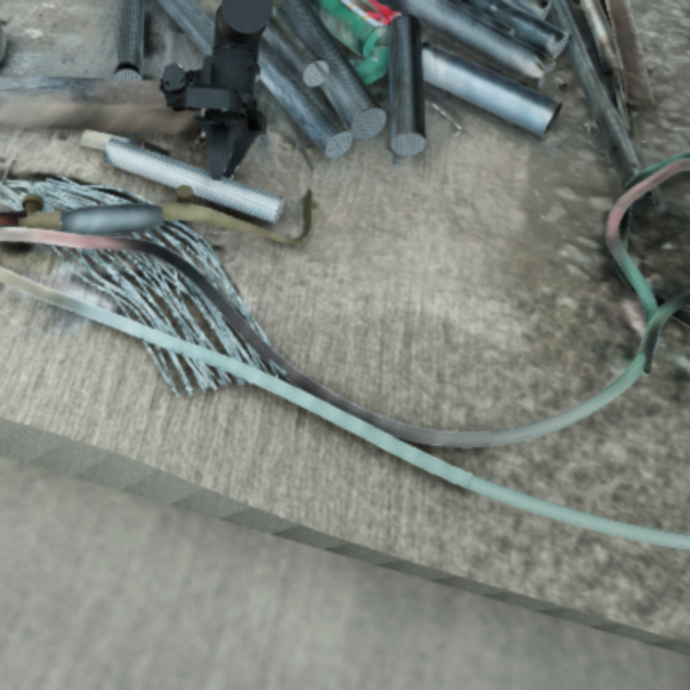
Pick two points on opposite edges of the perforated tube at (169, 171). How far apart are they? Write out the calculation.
Real size ≈ 23.9 cm
Edge pixels: (103, 148), (280, 211)
Size in pixels = √((280 - 103)² + (211 - 148)²) = 188 px
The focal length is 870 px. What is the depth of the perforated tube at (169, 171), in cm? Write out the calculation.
Distance from the camera = focal length × real size / size in pixels = 870 × 23.9 / 188 = 110.6 cm
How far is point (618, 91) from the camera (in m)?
1.253
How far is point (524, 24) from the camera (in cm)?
131.9
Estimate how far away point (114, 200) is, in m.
1.054
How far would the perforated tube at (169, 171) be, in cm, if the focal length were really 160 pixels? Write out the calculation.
Distance from the camera = focal length × real size / size in pixels = 160 × 23.9 / 188 = 20.3 cm
